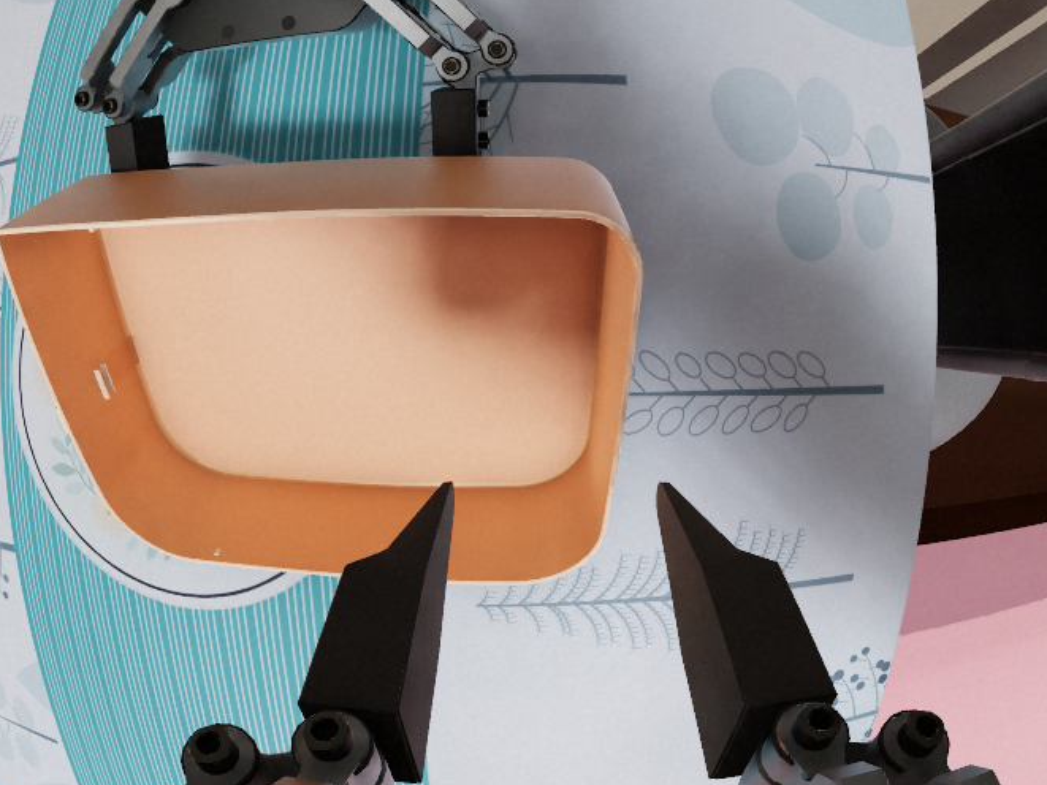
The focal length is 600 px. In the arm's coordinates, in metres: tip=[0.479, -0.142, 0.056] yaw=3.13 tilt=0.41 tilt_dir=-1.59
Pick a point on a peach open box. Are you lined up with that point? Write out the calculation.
Peach open box: pixel (322, 360)
Where the gripper would land: (543, 426)
Offset right in the image ≈ -0.076 m
Offset up in the image ≈ 0.024 m
Image right, in the arm's axes = (cos(yaw), sin(yaw)) = (cos(3.13), sin(3.13)) = (-1.000, 0.012)
Image up, in the arm's axes = (-sin(yaw), cos(yaw)) = (-0.012, -1.000)
Move = offset right * image right + offset up * image up = -0.076 * (-1.000, 0.012) + 0.024 * (-0.012, -1.000) = (0.076, -0.025) m
Target = tip + move = (0.479, -0.142) + (0.076, -0.025) = (0.555, -0.167) m
Length of the move = sqrt(0.076^2 + (-0.025)^2) = 0.080 m
Lined up (within 0.02 m)? 0.080 >= 0.02, so no
